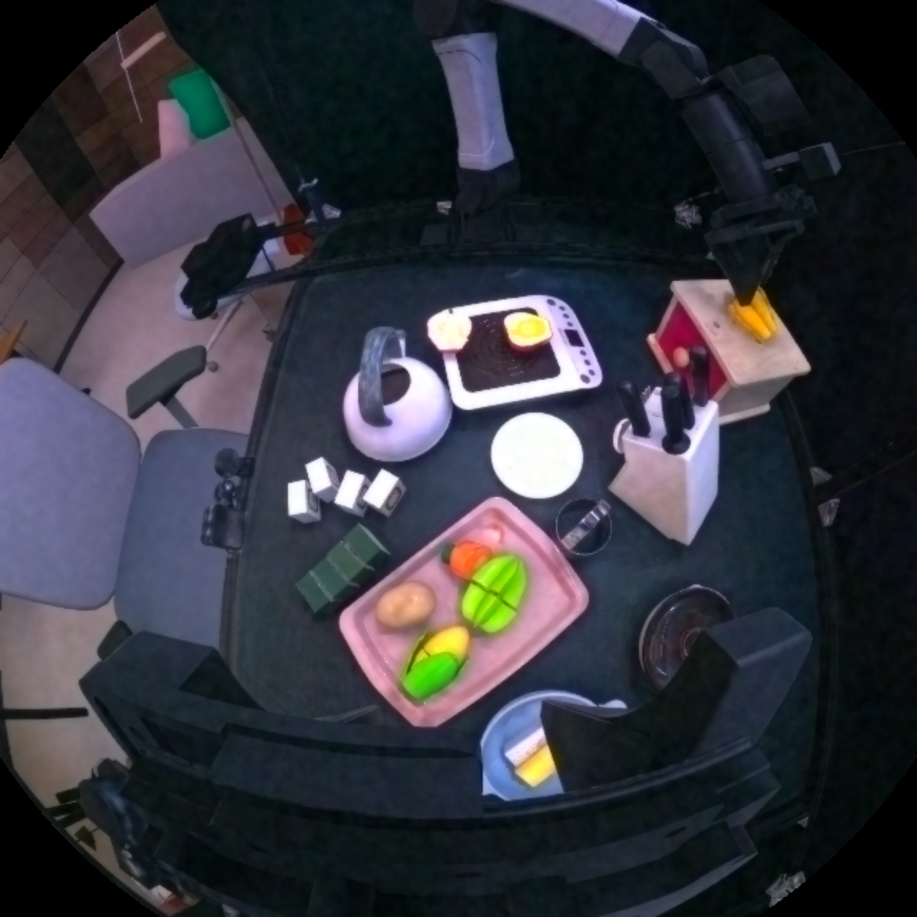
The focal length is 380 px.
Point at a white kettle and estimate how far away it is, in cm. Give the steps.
Location: (387, 401)
Edges: (346, 432), (431, 368)
Size in pixels = sqrt((431 - 346)^2 + (432 - 368)^2) = 106 px
Actual size: about 11.6 cm
Distance from the camera = focal length * actual size / size in pixels = 380 * 11.6 / 106 = 41.6 cm
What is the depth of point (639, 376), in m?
0.437
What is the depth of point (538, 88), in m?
0.402
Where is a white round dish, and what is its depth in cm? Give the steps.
Location: (540, 472)
Edges: (491, 455), (583, 455)
Size in pixels = 583 - 491 = 92 px
Actual size: about 9.9 cm
Distance from the camera = focal length * actual size / size in pixels = 380 * 9.9 / 92 = 40.9 cm
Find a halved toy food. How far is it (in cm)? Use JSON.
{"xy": [446, 337], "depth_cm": 40.8}
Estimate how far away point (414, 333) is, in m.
0.489
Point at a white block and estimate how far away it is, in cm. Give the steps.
Location: (381, 489)
Edges: (374, 508), (395, 477)
Size in pixels = sqrt((395 - 374)^2 + (508 - 477)^2) = 37 px
Actual size: about 3.7 cm
Distance from the camera = focal length * actual size / size in pixels = 380 * 3.7 / 37 = 38.0 cm
